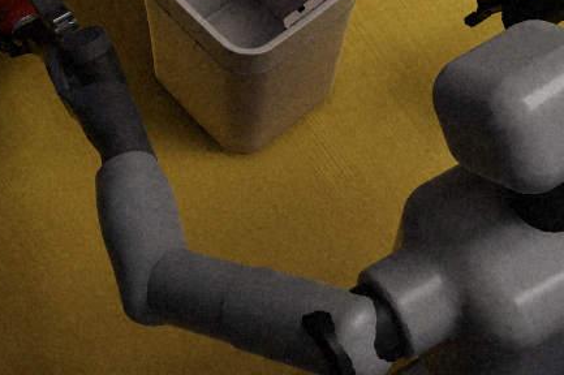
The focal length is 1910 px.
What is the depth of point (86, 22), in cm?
261.8
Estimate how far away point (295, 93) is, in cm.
244.7
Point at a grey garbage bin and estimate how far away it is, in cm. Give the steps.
Location: (274, 50)
Edge pixels: (147, 14), (351, 14)
Apparent size = 351 − 147 = 204 px
Actual size ≈ 25.8 cm
Distance = focal length × actual size ÷ apparent size = 1910 × 25.8 ÷ 204 = 241.6 cm
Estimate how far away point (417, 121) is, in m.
2.565
